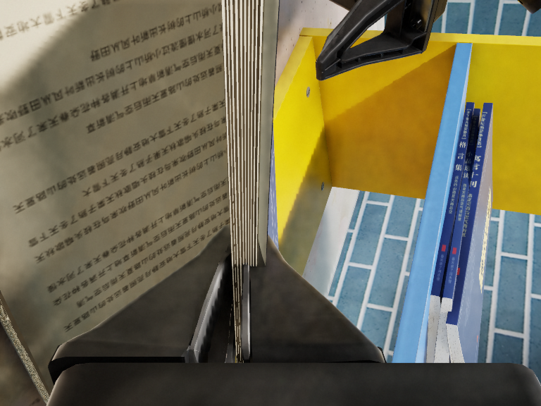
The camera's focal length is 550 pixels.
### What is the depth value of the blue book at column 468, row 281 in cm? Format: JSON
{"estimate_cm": 37.1}

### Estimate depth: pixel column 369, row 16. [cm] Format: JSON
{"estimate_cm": 26.7}

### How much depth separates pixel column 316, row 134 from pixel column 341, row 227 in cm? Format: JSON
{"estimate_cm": 22.9}

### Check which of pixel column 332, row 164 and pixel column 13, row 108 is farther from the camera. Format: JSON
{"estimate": "pixel column 332, row 164"}

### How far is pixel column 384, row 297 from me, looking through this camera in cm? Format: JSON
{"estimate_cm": 75.9}

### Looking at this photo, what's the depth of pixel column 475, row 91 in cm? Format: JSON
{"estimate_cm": 46.8}

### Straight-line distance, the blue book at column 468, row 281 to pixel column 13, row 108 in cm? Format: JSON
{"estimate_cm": 30.9}

